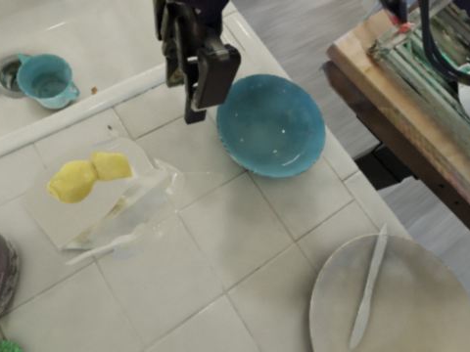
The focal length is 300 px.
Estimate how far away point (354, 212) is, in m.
0.416
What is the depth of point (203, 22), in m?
0.224
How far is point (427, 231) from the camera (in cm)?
145.8
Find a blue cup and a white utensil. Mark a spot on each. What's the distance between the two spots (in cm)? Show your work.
Blue cup: at (40, 74), depth ≈ 59.7 cm
White utensil: at (381, 242), depth ≈ 37.4 cm
Gap in the image plane ≈ 60.2 cm
Depth gap = 59.7 − 37.4 = 22.3 cm
Total distance = √(gap in the image plane² + depth gap²) = √(60.2² + 22.3²) = 64.2 cm
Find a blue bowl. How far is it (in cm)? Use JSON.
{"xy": [259, 126], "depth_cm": 42.8}
